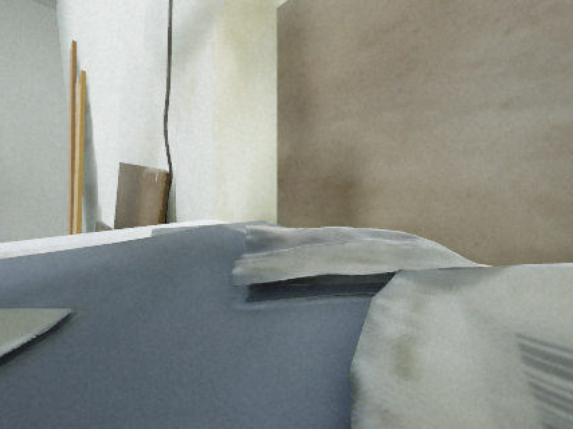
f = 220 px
What's the z-distance of the worn sandpaper near (295, 255) from the camera?
Answer:
10.6 centimetres
How far back from the lens is the spot at pixel (35, 311)?
Answer:
7.7 centimetres
In terms of distance to the camera, which is greater: the spot at pixel (220, 12) or the spot at pixel (210, 247)?
Answer:
The spot at pixel (220, 12)
How far off is the spot at pixel (306, 290) from whoever took this picture?
Answer:
9.5 centimetres
please estimate depth for the spot at pixel (81, 168)
Answer:
125.1 centimetres
Length of the straight line joining the worn sandpaper near (295, 255) and the spot at pixel (220, 12)?
Answer:
41.5 centimetres
Could you estimate how far the spot at pixel (248, 129) is from the camera?
Answer:
31.4 centimetres
